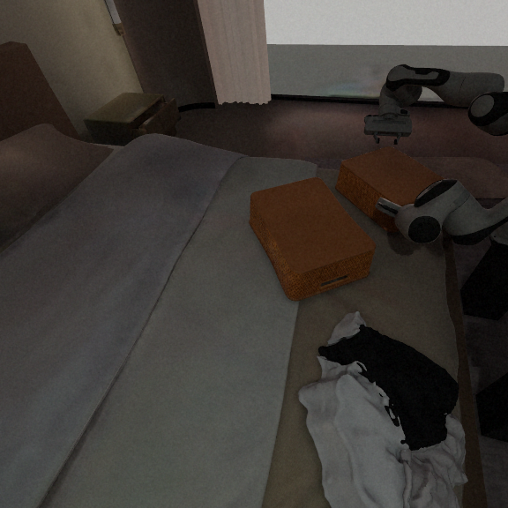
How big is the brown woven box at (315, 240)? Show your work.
True size: about 40.5 cm
Edges: (286, 183), (339, 286)
Apparent size = sqrt((339 - 286)^2 + (286 - 183)^2) = 116 px
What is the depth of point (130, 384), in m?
0.760
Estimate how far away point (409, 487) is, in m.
0.535
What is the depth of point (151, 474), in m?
0.628
